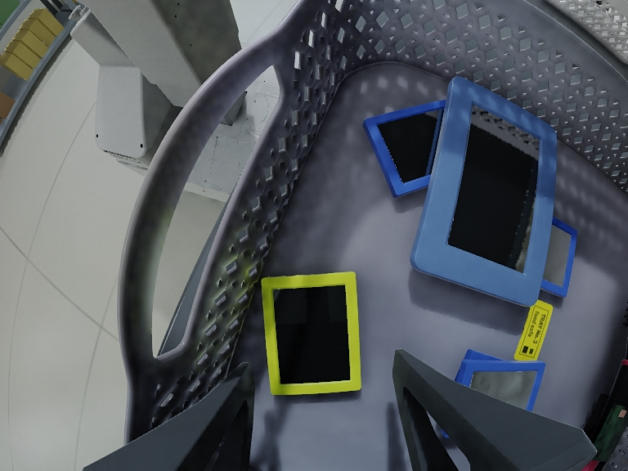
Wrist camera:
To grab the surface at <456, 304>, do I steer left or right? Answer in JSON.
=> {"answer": "right"}
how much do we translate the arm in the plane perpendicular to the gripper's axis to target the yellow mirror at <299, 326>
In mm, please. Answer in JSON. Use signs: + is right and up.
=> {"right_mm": -9, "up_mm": 6}
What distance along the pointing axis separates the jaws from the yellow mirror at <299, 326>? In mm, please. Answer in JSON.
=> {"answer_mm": 22}
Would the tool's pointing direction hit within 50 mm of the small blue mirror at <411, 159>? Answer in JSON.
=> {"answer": false}
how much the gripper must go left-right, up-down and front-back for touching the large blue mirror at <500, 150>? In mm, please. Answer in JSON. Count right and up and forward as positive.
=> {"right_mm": 92, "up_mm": 83, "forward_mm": 47}
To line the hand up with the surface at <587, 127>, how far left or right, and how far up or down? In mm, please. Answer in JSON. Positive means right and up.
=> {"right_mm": 161, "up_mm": 107}
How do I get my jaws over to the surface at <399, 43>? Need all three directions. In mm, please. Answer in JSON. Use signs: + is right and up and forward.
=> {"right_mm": 51, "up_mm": 144, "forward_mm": 93}
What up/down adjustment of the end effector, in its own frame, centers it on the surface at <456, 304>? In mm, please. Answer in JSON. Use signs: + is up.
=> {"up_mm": 9}
